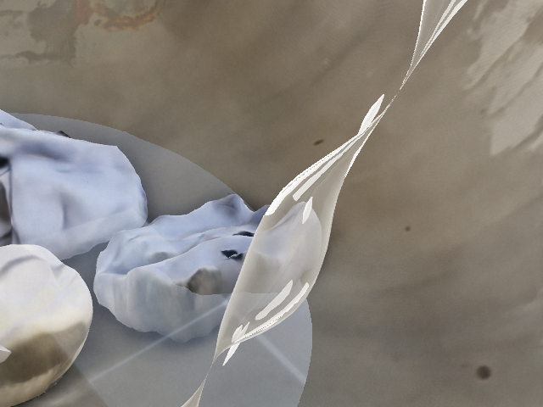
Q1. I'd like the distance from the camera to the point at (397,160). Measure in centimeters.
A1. about 30.5 centimetres

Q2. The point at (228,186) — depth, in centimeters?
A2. about 31.8 centimetres

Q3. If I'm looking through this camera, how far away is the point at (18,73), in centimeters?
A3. about 31.0 centimetres

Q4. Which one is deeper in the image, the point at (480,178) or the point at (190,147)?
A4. the point at (190,147)

